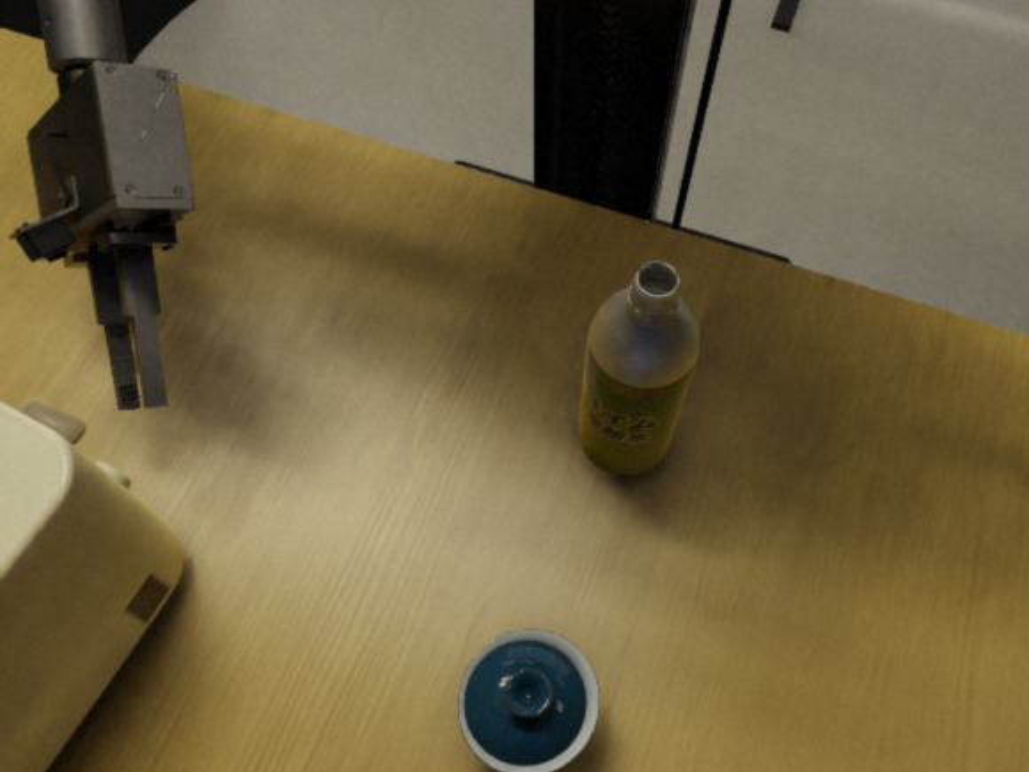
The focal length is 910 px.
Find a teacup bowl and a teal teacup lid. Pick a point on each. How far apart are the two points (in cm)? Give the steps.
Teacup bowl: at (526, 771), depth ≈ 51.3 cm
Teal teacup lid: at (518, 698), depth ≈ 51.0 cm
Offset across the image ≈ 4.2 cm
Depth offset = 51.3 − 51.0 = 0.3 cm
Straight-line distance = √(offset across the image² + depth offset²) = √(4.2² + 0.3²) = 4.2 cm
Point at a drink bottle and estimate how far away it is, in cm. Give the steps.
Pixel: (628, 428)
Opposite edges: (586, 351), (688, 385)
Size in pixels = √((688 − 586)² + (385 − 351)²) = 108 px
Physical size ≈ 6.3 cm
Distance from the camera = focal length × physical size ÷ size in pixels = 910 × 6.3 ÷ 108 = 53.1 cm
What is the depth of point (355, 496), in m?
0.63
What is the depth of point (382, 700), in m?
0.57
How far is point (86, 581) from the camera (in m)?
0.49
